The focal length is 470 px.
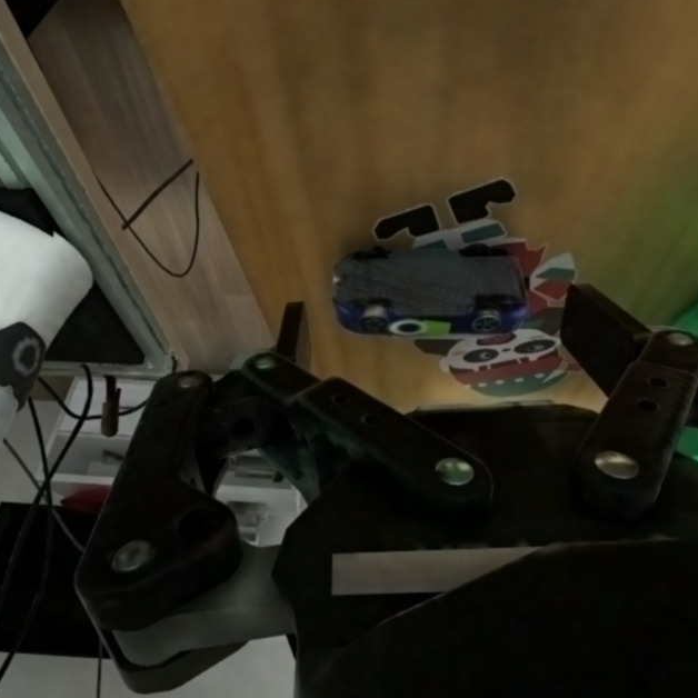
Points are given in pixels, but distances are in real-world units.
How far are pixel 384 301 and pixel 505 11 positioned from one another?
86 millimetres

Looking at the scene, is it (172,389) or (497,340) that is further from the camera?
(497,340)

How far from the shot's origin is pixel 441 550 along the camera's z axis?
6.8cm

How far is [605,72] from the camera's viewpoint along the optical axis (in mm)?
120

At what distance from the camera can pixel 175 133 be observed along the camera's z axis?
1.184m

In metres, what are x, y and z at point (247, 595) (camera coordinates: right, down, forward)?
(-0.016, 0.038, 0.072)

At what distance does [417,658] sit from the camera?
4.1cm

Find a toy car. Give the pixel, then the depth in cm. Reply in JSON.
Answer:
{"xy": [457, 285], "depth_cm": 16.4}

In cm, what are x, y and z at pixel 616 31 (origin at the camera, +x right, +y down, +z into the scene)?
(6.4, -7.6, 11.1)

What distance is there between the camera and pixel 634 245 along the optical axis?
17.2 centimetres

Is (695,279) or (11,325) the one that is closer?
(695,279)

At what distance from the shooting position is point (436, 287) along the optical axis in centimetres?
16.4

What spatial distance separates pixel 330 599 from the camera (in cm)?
6.5

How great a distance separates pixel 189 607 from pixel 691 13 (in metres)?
0.160

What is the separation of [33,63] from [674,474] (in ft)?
1.510

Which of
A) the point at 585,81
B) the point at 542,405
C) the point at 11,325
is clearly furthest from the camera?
the point at 11,325

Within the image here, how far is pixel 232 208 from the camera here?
161mm

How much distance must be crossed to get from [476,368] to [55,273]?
37.4 centimetres
